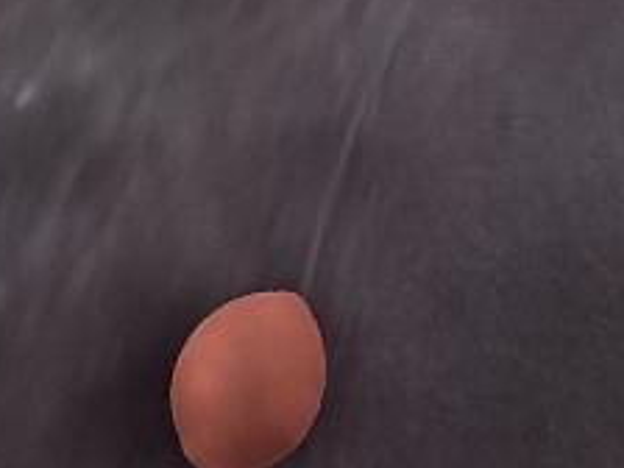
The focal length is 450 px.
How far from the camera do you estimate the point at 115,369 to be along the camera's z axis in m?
0.151

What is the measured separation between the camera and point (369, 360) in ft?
0.532

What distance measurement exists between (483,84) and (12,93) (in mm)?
238

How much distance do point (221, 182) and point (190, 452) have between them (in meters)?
0.108

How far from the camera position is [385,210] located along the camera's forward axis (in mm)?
192

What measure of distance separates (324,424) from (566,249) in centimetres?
12.0

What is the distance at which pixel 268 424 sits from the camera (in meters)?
0.115

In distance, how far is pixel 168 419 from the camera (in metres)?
0.146

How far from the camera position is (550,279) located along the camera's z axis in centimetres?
18.4

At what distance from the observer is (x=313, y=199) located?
191 millimetres

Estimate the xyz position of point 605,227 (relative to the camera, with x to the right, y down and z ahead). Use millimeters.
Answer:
(120, -5, 198)

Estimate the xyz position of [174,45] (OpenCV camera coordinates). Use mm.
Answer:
(-77, -103, 229)

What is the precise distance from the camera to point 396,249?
0.184 metres
